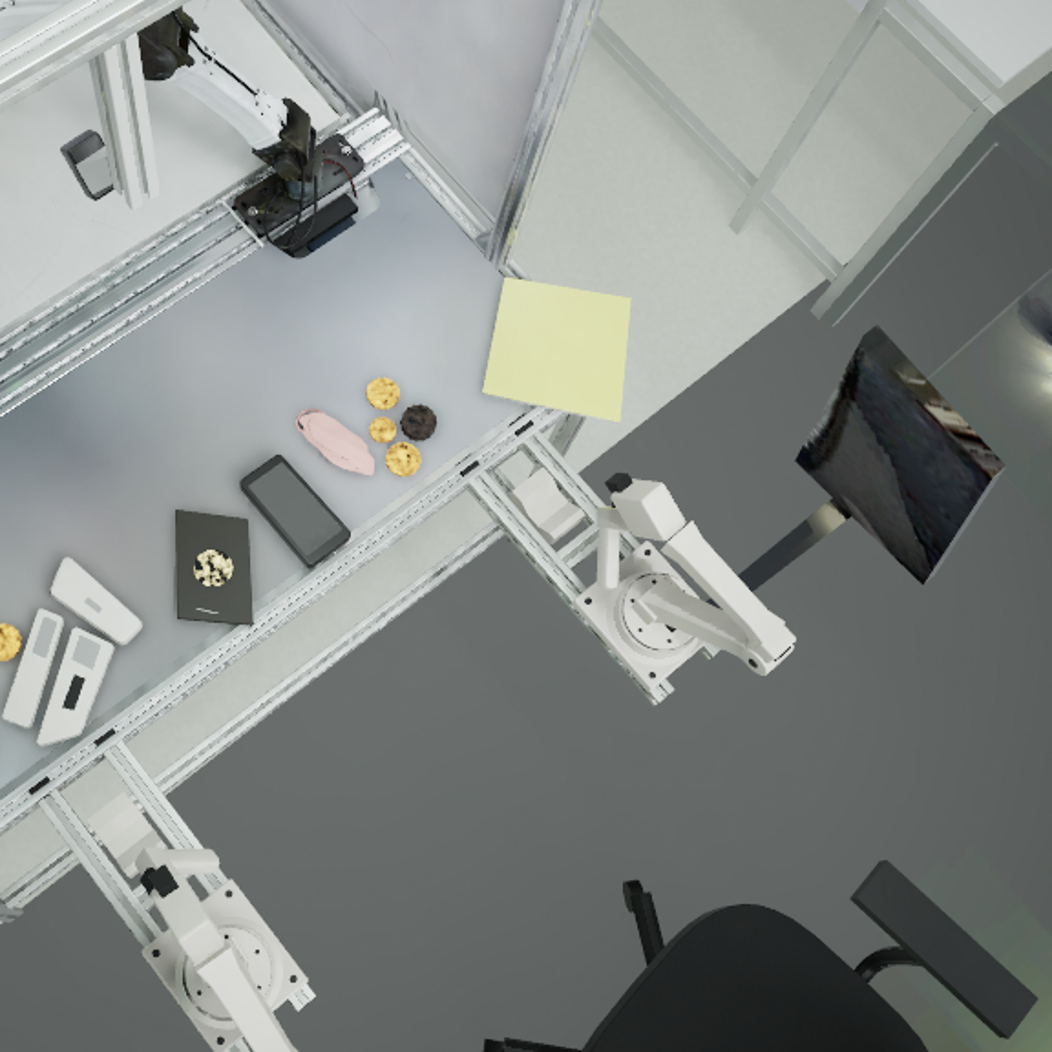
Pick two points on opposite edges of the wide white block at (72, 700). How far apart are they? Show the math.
Real size ≈ 14.3 cm
Opposite edges: (59, 741), (94, 635)
Size in the image = √((94 − 59)² + (741 − 635)²) = 112 px
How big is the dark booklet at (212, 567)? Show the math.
Real size ≈ 15.0 cm
Opposite edges: (211, 515), (215, 622)
Size in the image = √((215 − 211)² + (622 − 515)²) = 107 px
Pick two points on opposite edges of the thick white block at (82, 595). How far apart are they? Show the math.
Real size ≈ 13.5 cm
Opposite edges: (56, 572), (131, 638)
Size in the image = √((131 − 56)² + (638 − 572)²) = 100 px
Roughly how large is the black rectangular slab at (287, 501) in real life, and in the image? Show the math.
Real size ≈ 15.6 cm
Opposite edges: (259, 467), (331, 553)
Size in the image = √((331 − 259)² + (553 − 467)²) = 112 px
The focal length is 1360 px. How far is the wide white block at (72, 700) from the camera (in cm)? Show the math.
Distance from the camera = focal length × real size ÷ size in the image = 1360 × 14.3 ÷ 112 = 173.6 cm
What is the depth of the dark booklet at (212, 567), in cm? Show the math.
Distance from the camera = focal length × real size ÷ size in the image = 1360 × 15.0 ÷ 107 = 190.7 cm
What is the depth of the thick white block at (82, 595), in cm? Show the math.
Distance from the camera = focal length × real size ÷ size in the image = 1360 × 13.5 ÷ 100 = 183.6 cm
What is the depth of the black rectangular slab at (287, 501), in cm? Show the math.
Distance from the camera = focal length × real size ÷ size in the image = 1360 × 15.6 ÷ 112 = 189.4 cm
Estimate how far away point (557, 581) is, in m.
1.874
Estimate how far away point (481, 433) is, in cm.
192.9
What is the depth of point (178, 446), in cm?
189.2
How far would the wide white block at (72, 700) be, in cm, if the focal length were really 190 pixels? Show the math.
Distance from the camera = focal length × real size ÷ size in the image = 190 × 14.3 ÷ 112 = 24.3 cm
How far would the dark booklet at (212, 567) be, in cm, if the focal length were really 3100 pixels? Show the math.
Distance from the camera = focal length × real size ÷ size in the image = 3100 × 15.0 ÷ 107 = 434.6 cm
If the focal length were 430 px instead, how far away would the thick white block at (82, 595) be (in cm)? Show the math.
Distance from the camera = focal length × real size ÷ size in the image = 430 × 13.5 ÷ 100 = 58.0 cm
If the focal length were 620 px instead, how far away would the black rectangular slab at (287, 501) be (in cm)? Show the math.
Distance from the camera = focal length × real size ÷ size in the image = 620 × 15.6 ÷ 112 = 86.4 cm
